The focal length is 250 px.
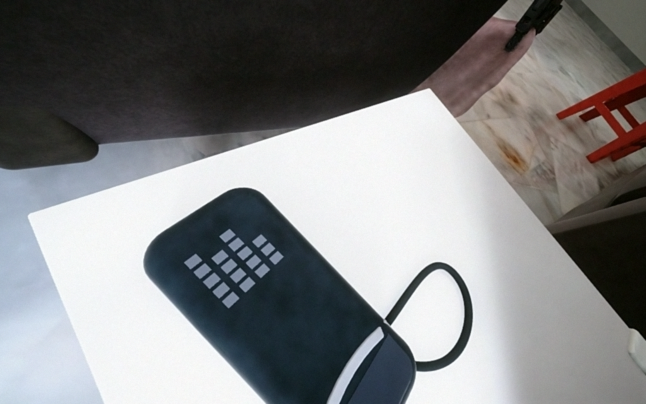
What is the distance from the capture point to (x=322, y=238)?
15.9 cm

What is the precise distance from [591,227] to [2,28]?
33.63 inches

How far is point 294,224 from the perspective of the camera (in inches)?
6.13

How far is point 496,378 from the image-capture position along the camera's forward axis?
162 mm

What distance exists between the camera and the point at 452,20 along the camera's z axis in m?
0.36

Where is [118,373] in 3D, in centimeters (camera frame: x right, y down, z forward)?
(-8.4, 7.1, 10.1)

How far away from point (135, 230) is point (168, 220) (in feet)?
0.05

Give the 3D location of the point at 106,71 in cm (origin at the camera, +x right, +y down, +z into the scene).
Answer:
(-23.1, -14.0, 26.2)

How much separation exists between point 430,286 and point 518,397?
0.09 meters

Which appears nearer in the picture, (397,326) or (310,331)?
(310,331)

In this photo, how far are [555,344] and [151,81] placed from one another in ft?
1.56

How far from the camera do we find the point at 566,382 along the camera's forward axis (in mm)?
181

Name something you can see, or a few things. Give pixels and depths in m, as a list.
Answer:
- dark rounded block (228, 264): 0.102 m
- red stool (617, 97): 1.295 m

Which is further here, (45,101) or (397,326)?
(45,101)

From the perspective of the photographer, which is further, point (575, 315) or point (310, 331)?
point (575, 315)

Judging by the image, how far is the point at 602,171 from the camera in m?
1.25

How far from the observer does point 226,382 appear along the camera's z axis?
11.2cm

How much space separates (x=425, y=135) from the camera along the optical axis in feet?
0.80
